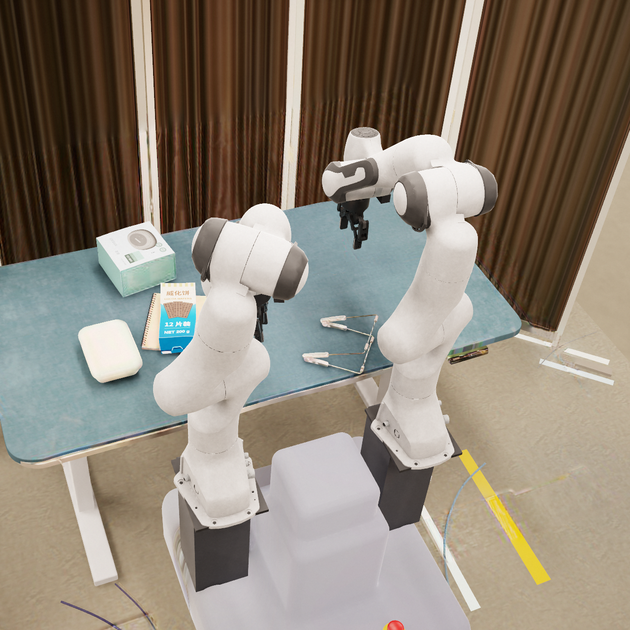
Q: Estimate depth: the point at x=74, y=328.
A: 8.0 feet
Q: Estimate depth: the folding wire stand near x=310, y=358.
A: 7.9 feet
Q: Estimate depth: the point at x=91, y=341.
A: 7.7 feet
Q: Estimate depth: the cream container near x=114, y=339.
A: 7.7 feet
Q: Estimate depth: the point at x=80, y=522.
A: 9.3 feet
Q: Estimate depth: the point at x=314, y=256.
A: 8.9 feet
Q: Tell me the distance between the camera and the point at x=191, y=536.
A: 7.2 feet
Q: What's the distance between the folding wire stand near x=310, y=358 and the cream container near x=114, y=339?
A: 1.7 feet
